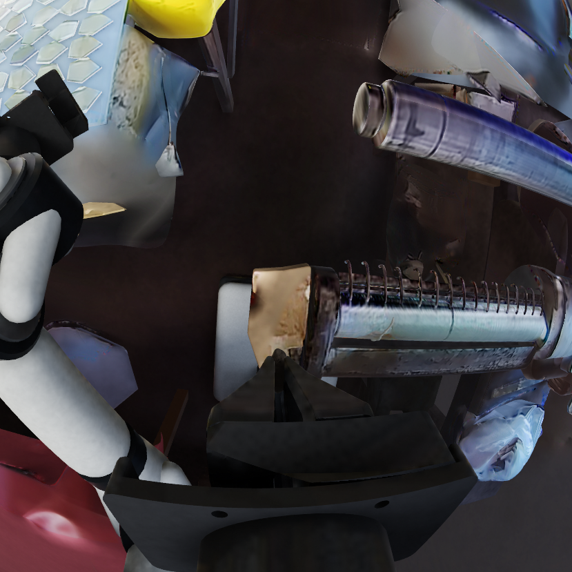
I'd like the distance from the camera to the long cylinder near (426, 112). No need to be exact.
5in.

Which is closer to the camera if you compare the light blue tiled board near (101, 58) and the crumpled plastic bag near (482, 444)?
The light blue tiled board.

please estimate depth for the spot at (78, 553)
No need to be exact.
17in.

the spot at (295, 279) further than 20in from cam
Return a boolean.
False

How far is the crumpled plastic bag near (482, 444) from the long cylinder near (426, 112)? No need to be exact.
24in.

